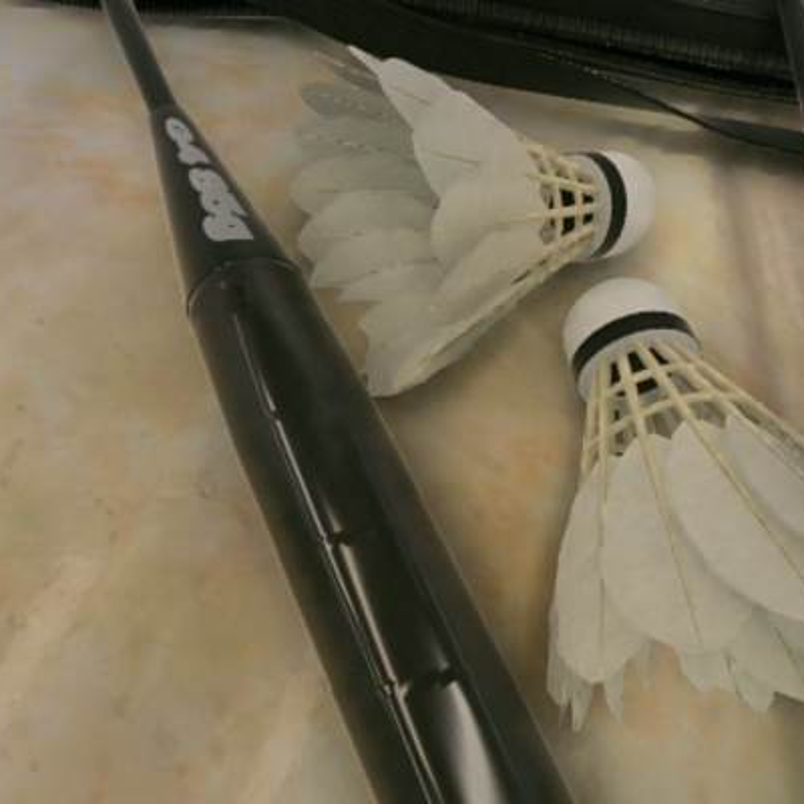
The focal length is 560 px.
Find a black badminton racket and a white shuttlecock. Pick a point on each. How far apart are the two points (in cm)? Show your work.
Black badminton racket: at (350, 567), depth ≈ 8.1 cm
White shuttlecock: at (694, 577), depth ≈ 7.0 cm
Gap in the image plane ≈ 4.5 cm
Depth gap = 8.1 − 7.0 = 1.1 cm
Total distance = √(gap in the image plane² + depth gap²) = √(4.5² + 1.1²) = 4.6 cm
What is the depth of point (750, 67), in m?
0.179
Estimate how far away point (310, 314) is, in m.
0.100
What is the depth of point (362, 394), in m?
0.098
